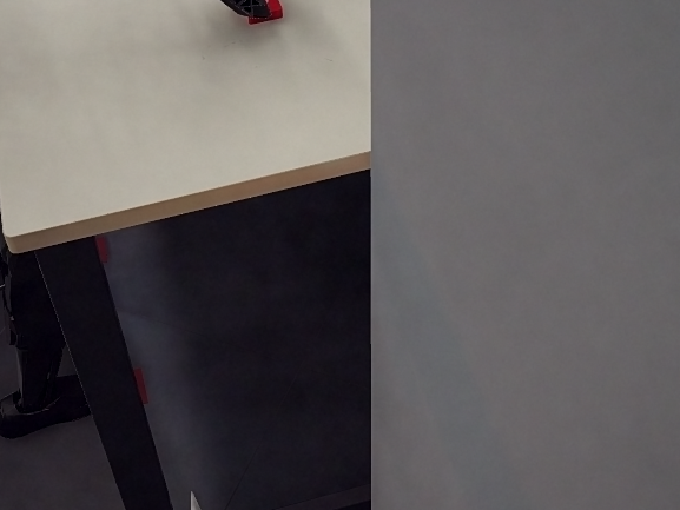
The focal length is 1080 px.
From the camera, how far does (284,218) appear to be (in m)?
1.867

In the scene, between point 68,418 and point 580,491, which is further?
point 68,418

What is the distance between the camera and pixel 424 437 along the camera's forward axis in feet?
2.677

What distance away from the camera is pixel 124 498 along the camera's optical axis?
46.74 inches

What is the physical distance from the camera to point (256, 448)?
155.8cm

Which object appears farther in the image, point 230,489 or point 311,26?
point 230,489

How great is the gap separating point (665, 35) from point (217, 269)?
4.867 feet

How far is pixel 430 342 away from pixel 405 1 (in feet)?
0.795

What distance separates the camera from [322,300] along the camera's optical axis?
5.708 feet

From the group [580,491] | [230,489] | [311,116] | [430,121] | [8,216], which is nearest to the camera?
[580,491]

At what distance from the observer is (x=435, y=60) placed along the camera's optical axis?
0.564 m

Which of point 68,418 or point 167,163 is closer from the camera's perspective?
point 167,163

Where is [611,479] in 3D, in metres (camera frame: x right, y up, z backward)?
(0.121, -0.101, -0.485)

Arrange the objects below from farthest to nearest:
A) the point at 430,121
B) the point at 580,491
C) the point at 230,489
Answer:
the point at 230,489, the point at 430,121, the point at 580,491

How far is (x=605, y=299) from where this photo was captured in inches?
17.35

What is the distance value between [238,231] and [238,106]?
0.978 metres

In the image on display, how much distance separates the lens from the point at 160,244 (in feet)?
6.019

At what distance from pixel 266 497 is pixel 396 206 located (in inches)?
34.67

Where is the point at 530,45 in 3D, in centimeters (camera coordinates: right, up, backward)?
(7.9, 8.6, -44.5)

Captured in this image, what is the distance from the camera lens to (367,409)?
1.598m

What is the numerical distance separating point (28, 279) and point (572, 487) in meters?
0.988

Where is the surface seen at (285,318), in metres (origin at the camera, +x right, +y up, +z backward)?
(-0.087, -0.102, -1.718)

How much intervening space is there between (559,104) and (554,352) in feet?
0.434
